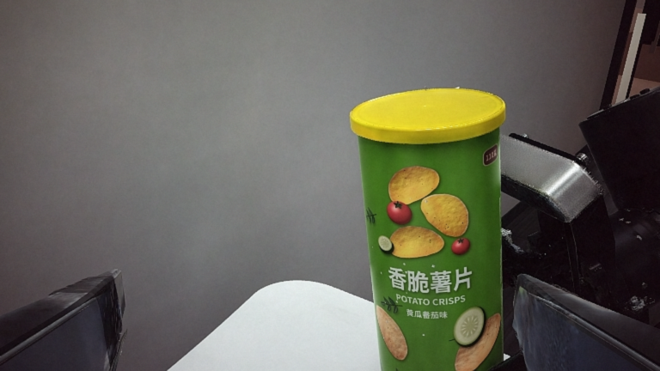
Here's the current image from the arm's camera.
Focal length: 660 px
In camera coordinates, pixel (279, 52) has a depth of 101.2 cm.
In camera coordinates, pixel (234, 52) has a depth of 92.5 cm.
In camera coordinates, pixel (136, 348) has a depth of 92.2 cm.
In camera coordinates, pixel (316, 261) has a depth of 129.3 cm.
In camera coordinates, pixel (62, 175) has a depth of 74.0 cm.
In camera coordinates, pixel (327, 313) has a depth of 56.1 cm.
